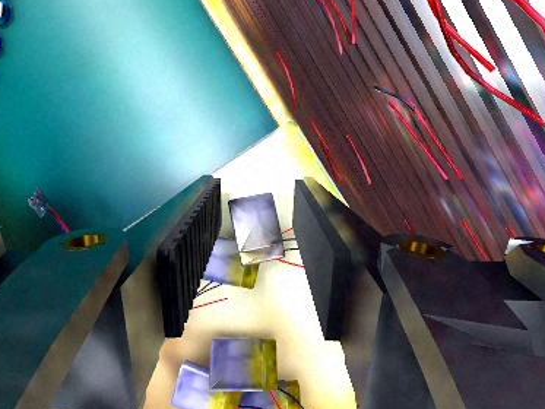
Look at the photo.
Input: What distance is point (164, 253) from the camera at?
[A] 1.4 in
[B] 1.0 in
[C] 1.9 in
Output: [C]
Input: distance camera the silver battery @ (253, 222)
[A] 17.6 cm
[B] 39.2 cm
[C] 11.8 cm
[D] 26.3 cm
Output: [C]
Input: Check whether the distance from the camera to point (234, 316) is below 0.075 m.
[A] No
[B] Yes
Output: [A]
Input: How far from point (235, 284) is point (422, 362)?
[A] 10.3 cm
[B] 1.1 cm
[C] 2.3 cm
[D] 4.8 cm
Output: [A]
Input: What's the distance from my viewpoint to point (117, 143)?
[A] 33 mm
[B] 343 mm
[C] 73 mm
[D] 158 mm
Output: [D]
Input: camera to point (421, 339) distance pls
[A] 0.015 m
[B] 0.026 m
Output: [B]
